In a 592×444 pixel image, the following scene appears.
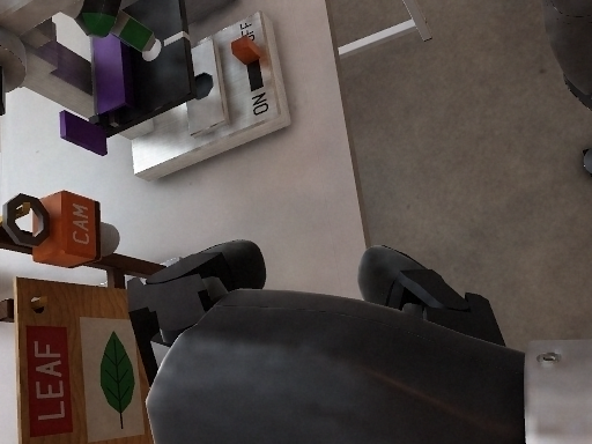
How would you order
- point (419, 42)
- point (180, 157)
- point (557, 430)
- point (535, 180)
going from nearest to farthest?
point (557, 430) → point (180, 157) → point (535, 180) → point (419, 42)

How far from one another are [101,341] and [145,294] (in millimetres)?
235

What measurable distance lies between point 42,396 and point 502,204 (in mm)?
962

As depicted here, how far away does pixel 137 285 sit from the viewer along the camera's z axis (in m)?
0.18

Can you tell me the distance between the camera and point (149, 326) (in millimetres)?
154

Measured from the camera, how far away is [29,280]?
349 millimetres

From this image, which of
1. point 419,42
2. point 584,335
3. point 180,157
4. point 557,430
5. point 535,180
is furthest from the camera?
point 419,42

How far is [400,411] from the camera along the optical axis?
103 mm

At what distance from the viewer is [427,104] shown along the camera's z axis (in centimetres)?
123.1

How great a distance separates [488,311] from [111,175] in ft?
1.50

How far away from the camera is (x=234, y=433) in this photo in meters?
0.11

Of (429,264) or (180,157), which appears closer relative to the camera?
(180,157)

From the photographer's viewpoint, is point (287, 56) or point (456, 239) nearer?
point (287, 56)

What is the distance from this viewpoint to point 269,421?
111 mm

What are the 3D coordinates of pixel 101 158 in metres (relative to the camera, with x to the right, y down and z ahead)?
(-0.192, -0.062, 0.574)

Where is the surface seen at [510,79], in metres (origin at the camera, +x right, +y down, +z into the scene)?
(0.428, -0.285, 1.164)

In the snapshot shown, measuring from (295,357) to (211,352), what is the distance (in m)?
0.02

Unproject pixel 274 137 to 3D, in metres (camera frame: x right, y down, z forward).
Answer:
(-0.018, -0.071, 0.487)

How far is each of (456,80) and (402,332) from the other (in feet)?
3.89

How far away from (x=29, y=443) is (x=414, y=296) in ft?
0.79

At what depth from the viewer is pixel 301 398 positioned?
0.11 meters

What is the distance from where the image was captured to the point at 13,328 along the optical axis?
57.5 centimetres

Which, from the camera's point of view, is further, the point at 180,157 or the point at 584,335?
the point at 584,335
